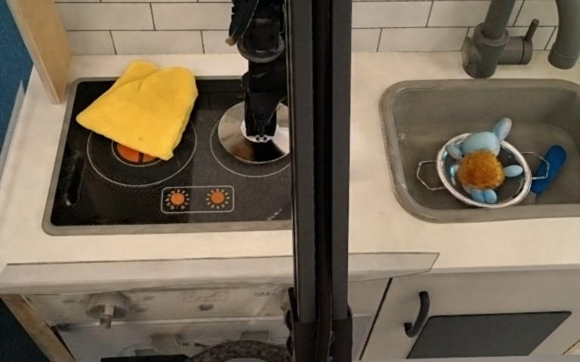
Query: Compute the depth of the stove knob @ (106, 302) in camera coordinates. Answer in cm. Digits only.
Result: 57.4
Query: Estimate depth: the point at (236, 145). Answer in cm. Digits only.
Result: 60.8
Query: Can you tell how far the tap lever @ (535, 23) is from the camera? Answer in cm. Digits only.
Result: 64.8
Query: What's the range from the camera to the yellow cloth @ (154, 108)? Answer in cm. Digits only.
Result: 62.9
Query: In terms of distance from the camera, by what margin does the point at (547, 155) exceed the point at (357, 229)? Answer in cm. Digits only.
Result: 12.1
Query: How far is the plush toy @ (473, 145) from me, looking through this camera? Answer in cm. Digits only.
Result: 66.0
